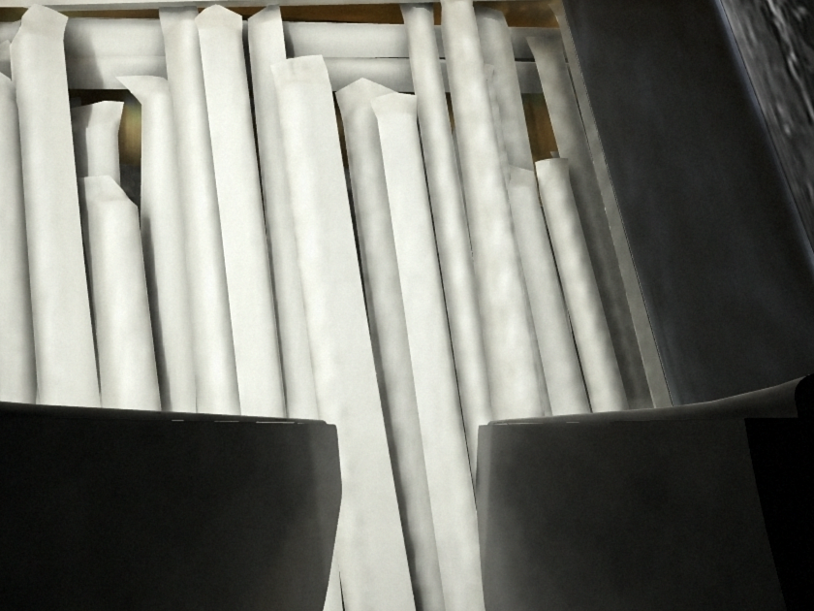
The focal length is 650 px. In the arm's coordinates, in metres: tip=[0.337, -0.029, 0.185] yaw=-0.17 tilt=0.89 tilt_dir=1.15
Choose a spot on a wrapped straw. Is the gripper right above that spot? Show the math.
Wrapped straw: pixel (349, 348)
Going straight down, the gripper lands at: (303, 487)
Offset right in the image ≈ 0.010 m
Offset up in the image ≈ 0.038 m
Image right, in the arm's axes = (cos(yaw), sin(yaw)) = (cos(-0.17), sin(-0.17)) = (0.986, -0.169)
Image up, in the arm's axes = (-sin(yaw), cos(yaw)) = (0.169, 0.986)
Move = offset right * image right + offset up * image up = 0.010 * (0.986, -0.169) + 0.038 * (0.169, 0.986) = (0.016, 0.036) m
Goal = tip + move = (0.337, -0.029) + (0.016, 0.036) = (0.353, 0.007) m
Distance to move = sqrt(0.016^2 + 0.036^2) = 0.039 m
Lined up (within 0.02 m)? 0.039 >= 0.02, so no
